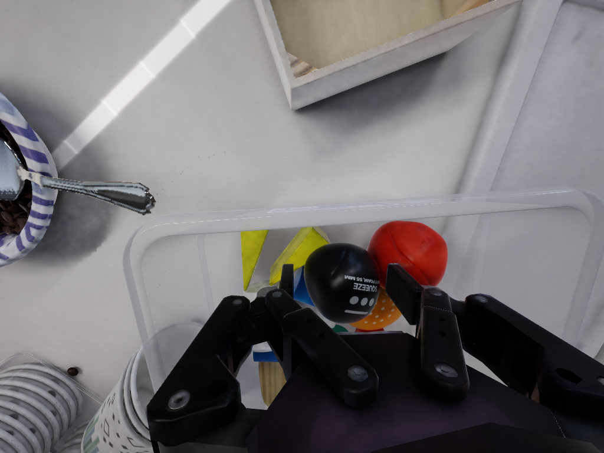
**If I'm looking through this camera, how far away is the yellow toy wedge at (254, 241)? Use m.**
About 0.189 m from the camera.

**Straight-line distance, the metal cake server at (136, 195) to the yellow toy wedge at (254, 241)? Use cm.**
Looks like 8.3 cm.

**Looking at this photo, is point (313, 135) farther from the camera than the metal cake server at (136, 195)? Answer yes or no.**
Yes

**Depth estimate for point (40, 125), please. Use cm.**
About 18.9 cm.

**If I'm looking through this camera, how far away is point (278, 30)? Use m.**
Point (278, 30) sits about 0.123 m away.

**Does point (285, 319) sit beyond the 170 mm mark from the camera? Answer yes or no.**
No

